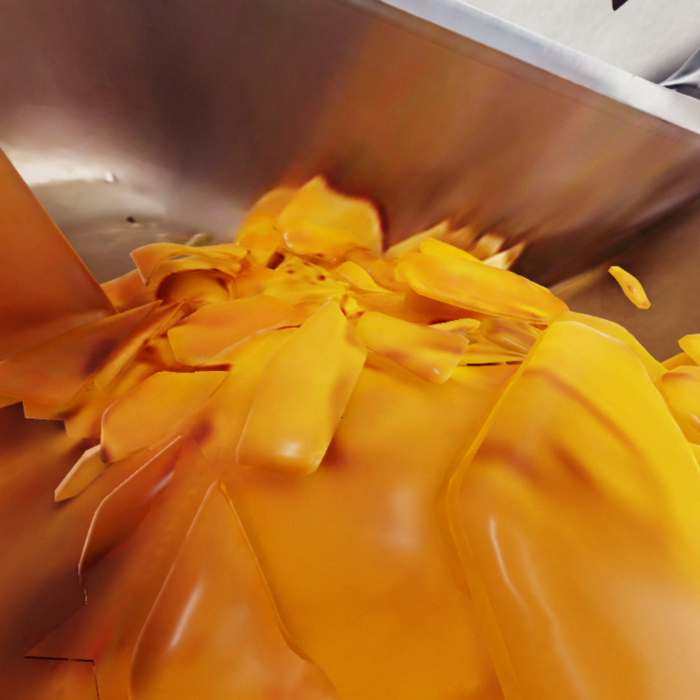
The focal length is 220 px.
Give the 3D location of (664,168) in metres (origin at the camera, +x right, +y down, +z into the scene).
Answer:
(0.176, -0.101, 0.123)

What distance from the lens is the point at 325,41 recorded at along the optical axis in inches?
4.78

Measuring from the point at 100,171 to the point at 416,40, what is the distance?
234mm

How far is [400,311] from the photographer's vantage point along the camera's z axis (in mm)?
121

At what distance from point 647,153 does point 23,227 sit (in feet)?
0.914

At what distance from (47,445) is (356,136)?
21.2 centimetres

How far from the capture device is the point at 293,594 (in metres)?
0.036

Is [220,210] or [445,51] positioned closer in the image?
[445,51]

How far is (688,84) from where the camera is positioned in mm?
137

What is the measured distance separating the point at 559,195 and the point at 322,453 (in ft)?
0.709

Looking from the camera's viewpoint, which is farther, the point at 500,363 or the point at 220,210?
the point at 220,210

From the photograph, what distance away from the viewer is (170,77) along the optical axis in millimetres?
144

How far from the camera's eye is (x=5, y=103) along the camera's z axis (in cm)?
13.3

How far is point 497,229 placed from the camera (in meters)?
0.167

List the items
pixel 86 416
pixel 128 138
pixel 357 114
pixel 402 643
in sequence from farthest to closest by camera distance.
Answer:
1. pixel 128 138
2. pixel 357 114
3. pixel 86 416
4. pixel 402 643

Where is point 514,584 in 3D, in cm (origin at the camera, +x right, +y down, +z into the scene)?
(1.4, 2.0, 1.9)

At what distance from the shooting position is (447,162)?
5.76 inches
